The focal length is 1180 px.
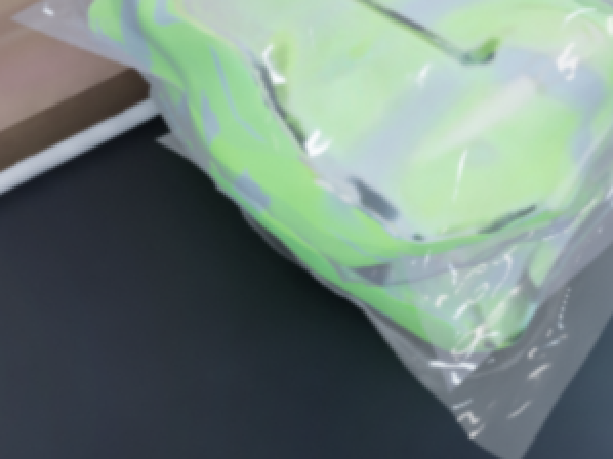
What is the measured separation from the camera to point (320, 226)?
0.29 meters

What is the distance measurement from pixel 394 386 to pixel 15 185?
0.13m

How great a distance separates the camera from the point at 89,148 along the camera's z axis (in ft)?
1.26

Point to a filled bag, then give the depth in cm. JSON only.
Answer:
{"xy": [421, 130], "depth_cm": 27.3}

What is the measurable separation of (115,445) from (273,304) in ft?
0.20

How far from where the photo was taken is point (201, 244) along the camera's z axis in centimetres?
36.3

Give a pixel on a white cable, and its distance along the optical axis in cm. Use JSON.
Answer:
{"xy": [93, 134], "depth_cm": 38.2}

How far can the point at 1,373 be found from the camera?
13.20 inches

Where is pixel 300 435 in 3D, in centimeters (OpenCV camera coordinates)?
(-0.1, 5.5, 32.3)

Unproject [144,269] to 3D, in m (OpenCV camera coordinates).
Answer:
(-0.048, 0.012, 0.357)

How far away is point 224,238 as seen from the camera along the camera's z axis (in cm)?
36.4

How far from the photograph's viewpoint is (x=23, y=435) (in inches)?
12.75

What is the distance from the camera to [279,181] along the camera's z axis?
0.29 metres

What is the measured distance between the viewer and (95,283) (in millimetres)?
354
